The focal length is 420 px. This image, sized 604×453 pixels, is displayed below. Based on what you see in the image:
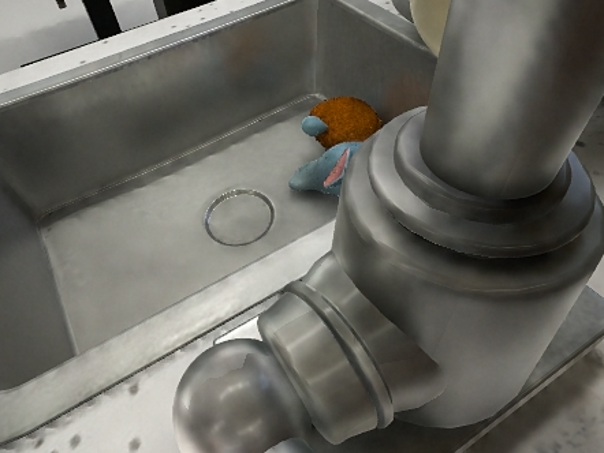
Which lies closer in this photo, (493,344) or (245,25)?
(493,344)

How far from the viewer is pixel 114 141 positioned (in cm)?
24.9

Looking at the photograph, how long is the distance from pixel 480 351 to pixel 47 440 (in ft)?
0.367

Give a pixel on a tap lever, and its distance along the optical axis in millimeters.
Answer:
[237, 415], 62 millimeters

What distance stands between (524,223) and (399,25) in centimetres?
21.1

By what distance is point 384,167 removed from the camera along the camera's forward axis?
6.3cm

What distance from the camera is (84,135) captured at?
23.7 cm

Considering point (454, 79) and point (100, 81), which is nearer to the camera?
point (454, 79)

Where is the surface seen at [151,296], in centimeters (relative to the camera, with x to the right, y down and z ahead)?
(-7.8, 3.6, 21.3)

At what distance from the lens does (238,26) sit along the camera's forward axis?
0.822ft

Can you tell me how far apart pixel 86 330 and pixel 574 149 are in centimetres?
22.8

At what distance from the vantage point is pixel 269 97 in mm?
293

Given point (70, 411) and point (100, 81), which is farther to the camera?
point (100, 81)

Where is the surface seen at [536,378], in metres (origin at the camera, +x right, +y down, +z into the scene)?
(0.052, 0.034, 0.099)

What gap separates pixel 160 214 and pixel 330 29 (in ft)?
0.527

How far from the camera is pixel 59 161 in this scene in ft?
0.781

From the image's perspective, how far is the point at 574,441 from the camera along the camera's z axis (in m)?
0.107

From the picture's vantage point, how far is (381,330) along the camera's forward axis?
0.068m
